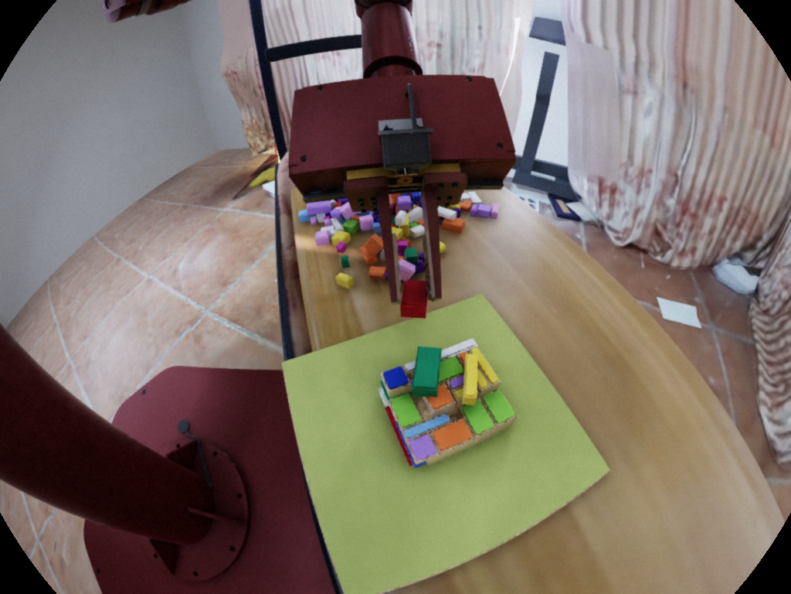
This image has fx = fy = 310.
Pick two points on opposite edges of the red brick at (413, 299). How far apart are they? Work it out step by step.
True span ≈ 2.5 cm
Edge pixels: (412, 317), (415, 280)
Apparent span = √((415 − 412)² + (317 − 280)²) = 37 px
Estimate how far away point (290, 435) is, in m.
0.439
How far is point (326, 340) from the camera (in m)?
0.263
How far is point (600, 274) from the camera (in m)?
0.295
